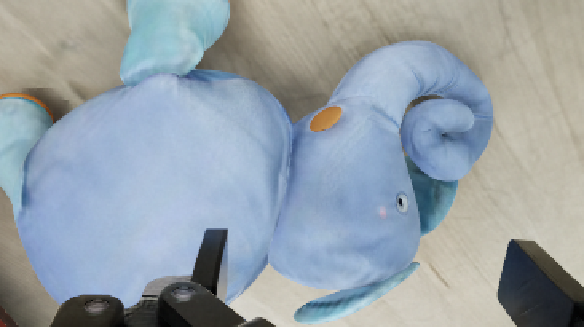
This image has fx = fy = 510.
The gripper-frame vertical offset from the gripper line to the point at [458, 326] comes out to 197 millimetres down.
The horizontal offset in the image from the tool tip to the blue plush elephant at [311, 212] is 11 millimetres left.
To touch the point at [182, 56], the robot must shift its gripper 65 millimetres left, 55 millimetres up and 55 millimetres forward.
The remaining forward travel before the fingers are even with the blue plush elephant is 53 millimetres.
The horizontal offset in the image from the tool tip to the point at [96, 0] is 118 millimetres left.
The camera is separated from the point at [96, 0] by 256 millimetres.
